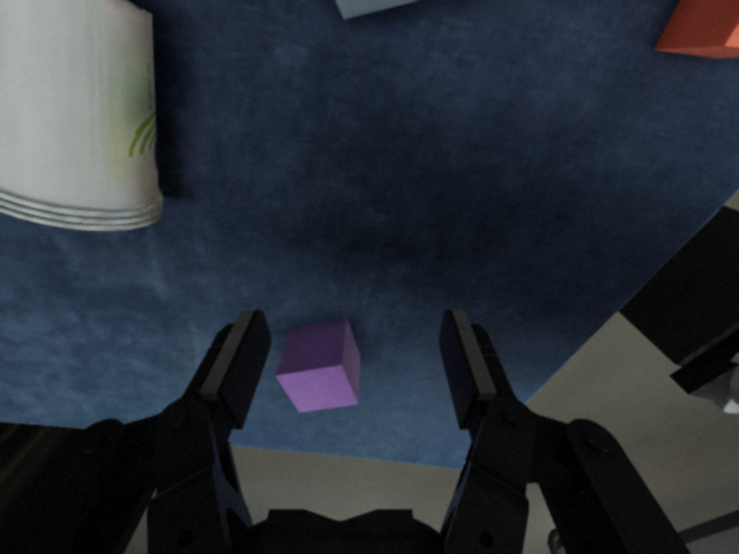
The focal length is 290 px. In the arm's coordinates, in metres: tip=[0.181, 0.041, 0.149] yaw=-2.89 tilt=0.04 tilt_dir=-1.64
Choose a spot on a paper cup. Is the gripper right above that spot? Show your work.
Paper cup: pixel (2, 201)
Going straight down, the gripper lands at: (358, 225)
Gap right in the image ~ -0.142 m
Gap up in the image ~ 0.043 m
Image right, in the arm's axes = (cos(yaw), sin(yaw)) = (cos(-2.89), sin(-2.89)) = (-0.969, -0.249)
Image up, in the arm's axes = (-sin(yaw), cos(yaw)) = (0.249, -0.969)
Move = gap right * image right + gap up * image up = -0.142 * (-0.969, -0.249) + 0.043 * (0.249, -0.969) = (0.148, -0.006) m
Target = tip + move = (0.181, 0.041) + (0.148, -0.006) = (0.329, 0.035) m
Distance to move = sqrt(0.148**2 + (-0.006)**2) = 0.148 m
Lined up (within 0.02 m)? 0.148 >= 0.02, so no
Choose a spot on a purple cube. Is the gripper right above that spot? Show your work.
Purple cube: pixel (315, 369)
Going straight down, the gripper lands at: (358, 225)
Gap right in the image ~ -0.032 m
Gap up in the image ~ -0.088 m
Image right, in the arm's axes = (cos(yaw), sin(yaw)) = (cos(-2.89), sin(-2.89)) = (-0.969, -0.249)
Image up, in the arm's axes = (-sin(yaw), cos(yaw)) = (0.249, -0.969)
Move = gap right * image right + gap up * image up = -0.032 * (-0.969, -0.249) + (-0.088) * (0.249, -0.969) = (0.009, 0.093) m
Target = tip + move = (0.181, 0.041) + (0.009, 0.093) = (0.190, 0.134) m
Distance to move = sqrt(0.009**2 + 0.093**2) = 0.093 m
Lined up (within 0.02 m)? 0.093 >= 0.02, so no
